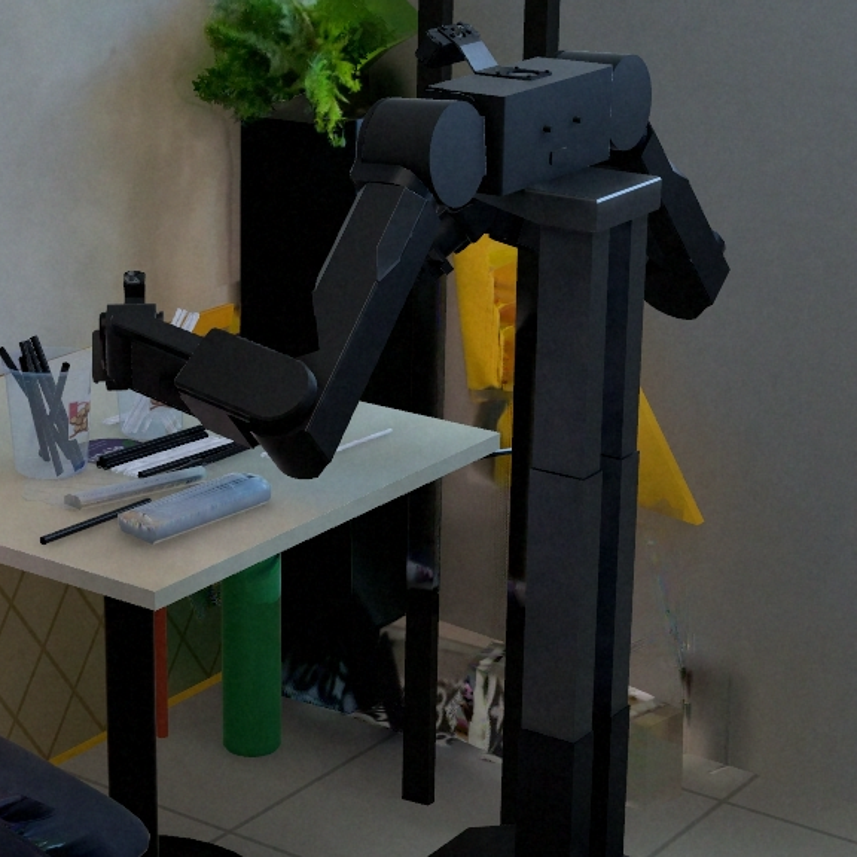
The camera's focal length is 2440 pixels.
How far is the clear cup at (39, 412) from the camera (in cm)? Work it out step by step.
Actual size ≈ 11.5 cm
Edge pixels: (8, 412), (90, 412)
Apparent size = 90 − 8 = 82 px
Depth = focal length × actual size / apparent size = 2440 × 11.5 / 82 = 342.2 cm
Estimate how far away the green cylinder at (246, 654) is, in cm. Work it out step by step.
Actual size ≈ 10.4 cm
Edge pixels: (222, 654), (281, 654)
Apparent size = 281 − 222 = 59 px
Depth = focal length × actual size / apparent size = 2440 × 10.4 / 59 = 430.1 cm
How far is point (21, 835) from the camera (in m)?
3.042
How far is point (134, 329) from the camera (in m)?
2.753
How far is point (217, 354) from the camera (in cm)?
265.5
